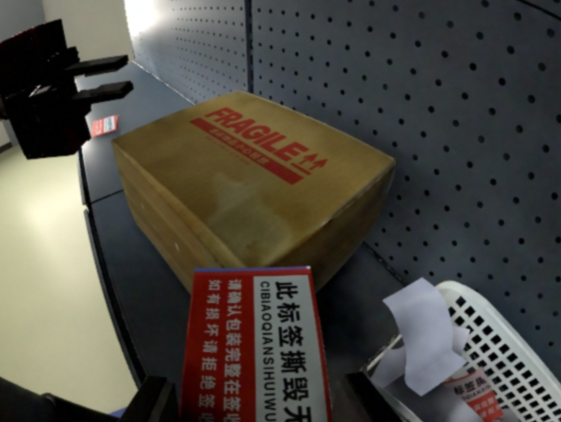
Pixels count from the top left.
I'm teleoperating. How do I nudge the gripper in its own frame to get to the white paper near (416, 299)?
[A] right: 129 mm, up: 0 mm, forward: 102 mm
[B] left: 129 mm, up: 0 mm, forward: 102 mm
A
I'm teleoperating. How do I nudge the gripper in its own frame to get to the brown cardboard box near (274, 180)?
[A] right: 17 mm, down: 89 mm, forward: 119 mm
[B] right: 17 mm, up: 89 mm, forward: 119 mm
B
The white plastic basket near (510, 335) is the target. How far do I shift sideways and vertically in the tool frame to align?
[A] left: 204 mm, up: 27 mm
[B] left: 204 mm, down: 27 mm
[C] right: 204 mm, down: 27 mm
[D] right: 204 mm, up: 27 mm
C
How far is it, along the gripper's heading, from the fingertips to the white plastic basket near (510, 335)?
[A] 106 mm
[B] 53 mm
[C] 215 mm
B
